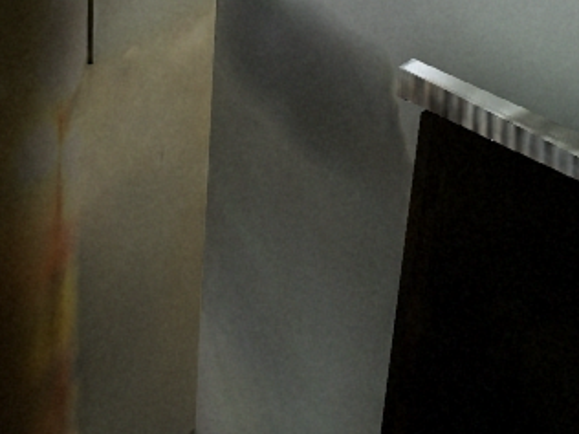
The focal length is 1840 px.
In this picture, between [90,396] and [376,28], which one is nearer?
[376,28]

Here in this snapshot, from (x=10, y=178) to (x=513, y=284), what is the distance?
572 millimetres

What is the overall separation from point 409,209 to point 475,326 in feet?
0.546

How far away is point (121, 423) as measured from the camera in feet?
7.914

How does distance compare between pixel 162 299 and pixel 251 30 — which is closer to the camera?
pixel 251 30

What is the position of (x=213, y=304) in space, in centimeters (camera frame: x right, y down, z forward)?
(-10.0, 11.6, 243.4)

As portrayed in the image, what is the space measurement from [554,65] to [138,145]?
540 millimetres

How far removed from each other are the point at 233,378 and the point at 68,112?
1.829ft

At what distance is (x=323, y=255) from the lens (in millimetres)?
2256

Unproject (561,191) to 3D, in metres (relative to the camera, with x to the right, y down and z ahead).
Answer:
(0.292, -0.028, 1.964)

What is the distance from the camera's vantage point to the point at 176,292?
7.837 feet

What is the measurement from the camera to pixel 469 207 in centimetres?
206.1

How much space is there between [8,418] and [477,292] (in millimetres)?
579

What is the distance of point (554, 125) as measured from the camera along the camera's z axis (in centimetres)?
193.1

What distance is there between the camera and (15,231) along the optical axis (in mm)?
2067

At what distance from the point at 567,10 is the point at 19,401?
0.818 metres

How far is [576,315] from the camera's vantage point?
6.636 ft

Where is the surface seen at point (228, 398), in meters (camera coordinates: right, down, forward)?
(-0.083, 0.246, 2.496)

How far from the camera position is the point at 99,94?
2088 millimetres

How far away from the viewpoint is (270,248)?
2314 mm

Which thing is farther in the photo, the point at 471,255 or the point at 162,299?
the point at 162,299
